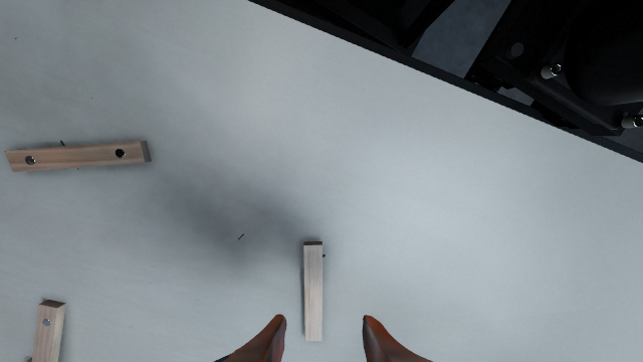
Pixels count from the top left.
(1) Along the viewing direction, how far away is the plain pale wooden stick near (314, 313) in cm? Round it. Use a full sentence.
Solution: From the look of it, the plain pale wooden stick near (314, 313) is 20 centimeters from the camera.
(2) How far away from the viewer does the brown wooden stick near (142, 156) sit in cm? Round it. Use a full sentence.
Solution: The estimated depth of the brown wooden stick near (142, 156) from the camera is 16 centimeters.
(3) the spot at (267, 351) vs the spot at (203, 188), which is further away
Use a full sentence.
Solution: Of the spot at (267, 351) and the spot at (203, 188), the camera is farther from the spot at (203, 188).
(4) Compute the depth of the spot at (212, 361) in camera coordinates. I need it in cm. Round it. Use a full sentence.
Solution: The camera is separated from the spot at (212, 361) by 22 centimeters.
